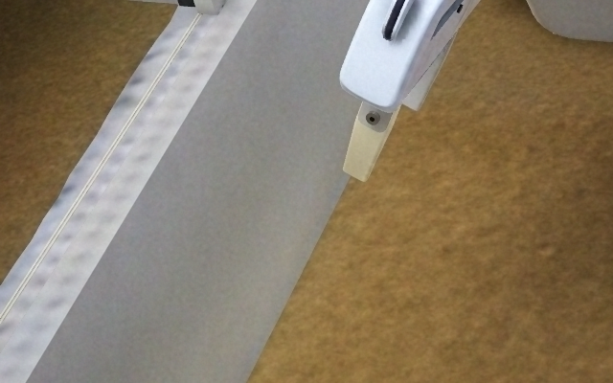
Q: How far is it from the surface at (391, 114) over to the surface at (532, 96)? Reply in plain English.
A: Best guess: 0.49 m.
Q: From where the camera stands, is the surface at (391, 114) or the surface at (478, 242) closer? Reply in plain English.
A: That would be the surface at (391, 114).
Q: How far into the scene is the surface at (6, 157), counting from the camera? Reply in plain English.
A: 1.21 m.
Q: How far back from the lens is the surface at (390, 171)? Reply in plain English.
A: Depth: 1.46 m.
